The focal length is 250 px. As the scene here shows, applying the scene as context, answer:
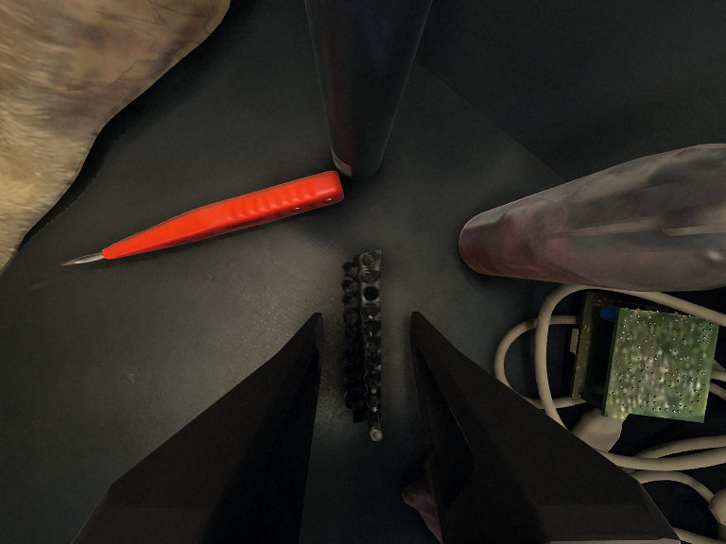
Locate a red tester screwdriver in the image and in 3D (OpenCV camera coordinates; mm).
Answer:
(290, 198), at (-32, -33, 111)

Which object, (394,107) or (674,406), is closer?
(394,107)

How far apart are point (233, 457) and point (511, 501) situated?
0.155ft

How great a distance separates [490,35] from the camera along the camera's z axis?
0.314ft

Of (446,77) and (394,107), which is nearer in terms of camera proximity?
(394,107)

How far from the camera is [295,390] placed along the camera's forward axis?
71 mm

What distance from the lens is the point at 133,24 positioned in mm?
90

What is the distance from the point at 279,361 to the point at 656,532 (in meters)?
0.074

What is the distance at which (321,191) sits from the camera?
4.39 inches

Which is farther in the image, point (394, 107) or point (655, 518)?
point (394, 107)

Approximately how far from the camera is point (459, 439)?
8.4 centimetres

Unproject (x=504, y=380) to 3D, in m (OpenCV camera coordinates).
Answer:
(0.074, 0.057, 0.132)

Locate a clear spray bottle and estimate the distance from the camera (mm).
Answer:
[637, 205], 50 mm

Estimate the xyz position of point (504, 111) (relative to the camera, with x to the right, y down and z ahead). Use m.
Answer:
(0.068, -0.077, 0.120)

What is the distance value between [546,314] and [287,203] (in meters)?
0.128

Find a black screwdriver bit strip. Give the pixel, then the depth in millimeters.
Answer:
(365, 314), 114 millimeters

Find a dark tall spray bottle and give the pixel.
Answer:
[362, 37]

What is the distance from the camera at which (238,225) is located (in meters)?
0.118

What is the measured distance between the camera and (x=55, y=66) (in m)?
0.086

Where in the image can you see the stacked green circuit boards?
[663, 362]

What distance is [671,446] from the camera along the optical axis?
0.132 meters
